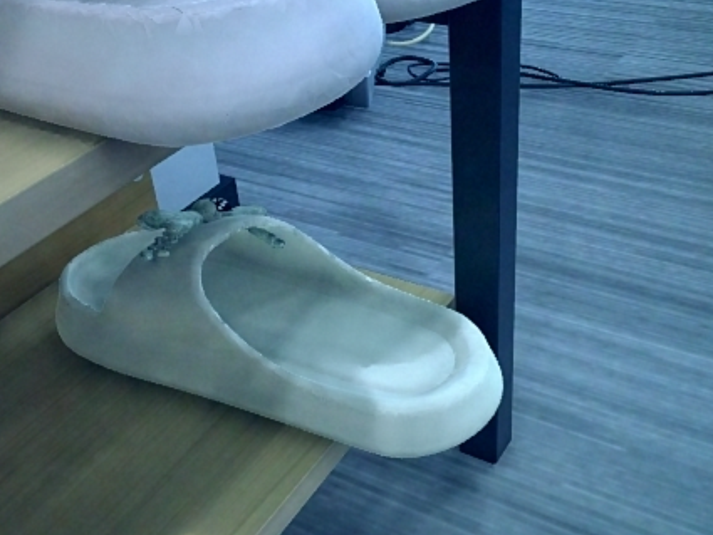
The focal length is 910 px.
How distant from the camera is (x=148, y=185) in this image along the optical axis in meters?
0.608

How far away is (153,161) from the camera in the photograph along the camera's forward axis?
0.266 metres

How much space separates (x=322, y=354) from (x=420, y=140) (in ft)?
1.664

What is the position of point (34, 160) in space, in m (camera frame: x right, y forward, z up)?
(-0.086, 0.240, 0.029)

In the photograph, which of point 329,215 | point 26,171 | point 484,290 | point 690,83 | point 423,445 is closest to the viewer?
point 26,171

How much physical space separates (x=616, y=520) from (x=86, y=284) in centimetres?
32.5

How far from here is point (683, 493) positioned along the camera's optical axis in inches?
20.55

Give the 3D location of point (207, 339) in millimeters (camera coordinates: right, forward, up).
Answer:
(-72, 436, -35)

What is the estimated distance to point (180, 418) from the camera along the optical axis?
446 millimetres

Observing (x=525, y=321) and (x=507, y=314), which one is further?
(x=525, y=321)

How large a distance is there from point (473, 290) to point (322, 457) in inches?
4.86

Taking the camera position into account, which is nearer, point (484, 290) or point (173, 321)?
point (173, 321)

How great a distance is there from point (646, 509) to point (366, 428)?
7.96 inches

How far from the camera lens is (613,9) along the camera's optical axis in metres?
1.181

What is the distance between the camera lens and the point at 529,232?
760 millimetres

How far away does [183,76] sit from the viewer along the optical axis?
0.225m

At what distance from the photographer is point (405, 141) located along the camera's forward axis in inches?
36.00
